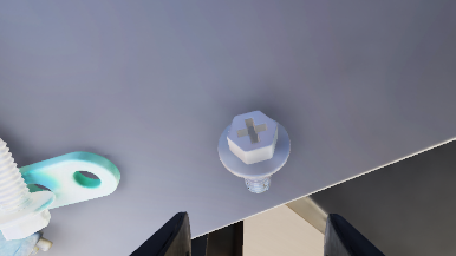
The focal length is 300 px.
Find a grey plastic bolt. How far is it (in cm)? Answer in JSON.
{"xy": [256, 145], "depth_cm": 12.4}
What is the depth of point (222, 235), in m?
0.318
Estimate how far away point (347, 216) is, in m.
0.460
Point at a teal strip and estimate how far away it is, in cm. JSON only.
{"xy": [70, 181], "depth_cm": 17.3}
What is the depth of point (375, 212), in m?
0.453
